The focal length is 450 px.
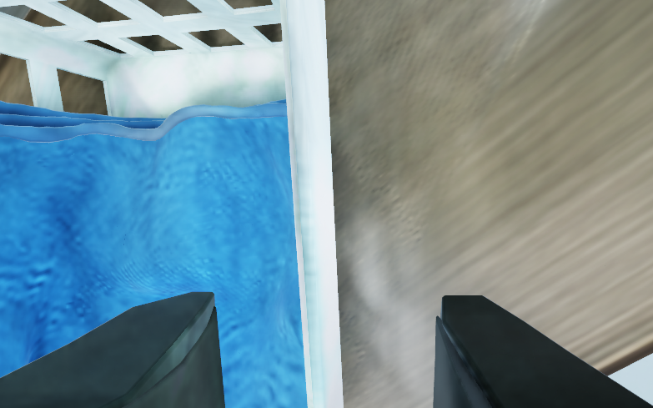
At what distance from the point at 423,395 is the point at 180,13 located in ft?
0.40

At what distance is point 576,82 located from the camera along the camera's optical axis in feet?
0.31

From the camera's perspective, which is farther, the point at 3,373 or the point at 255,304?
the point at 255,304

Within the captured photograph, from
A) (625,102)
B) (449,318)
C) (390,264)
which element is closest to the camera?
(449,318)

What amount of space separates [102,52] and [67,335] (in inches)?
2.86

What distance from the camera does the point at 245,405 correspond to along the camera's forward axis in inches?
4.55

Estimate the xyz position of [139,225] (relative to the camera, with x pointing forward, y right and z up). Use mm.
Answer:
(113, -45, -5)

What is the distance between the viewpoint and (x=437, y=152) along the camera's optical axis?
0.11 metres

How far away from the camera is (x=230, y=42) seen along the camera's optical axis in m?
0.12

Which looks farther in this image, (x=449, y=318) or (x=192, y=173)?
(x=192, y=173)

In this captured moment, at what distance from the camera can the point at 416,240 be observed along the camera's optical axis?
0.373ft

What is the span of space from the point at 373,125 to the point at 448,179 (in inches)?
0.89

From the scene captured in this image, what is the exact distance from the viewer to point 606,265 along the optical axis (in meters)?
0.10

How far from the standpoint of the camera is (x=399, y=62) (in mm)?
105

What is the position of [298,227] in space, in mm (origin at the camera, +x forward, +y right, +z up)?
(64, -4, -3)

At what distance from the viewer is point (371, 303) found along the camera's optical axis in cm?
12.2

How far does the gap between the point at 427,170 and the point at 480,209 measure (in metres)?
0.02
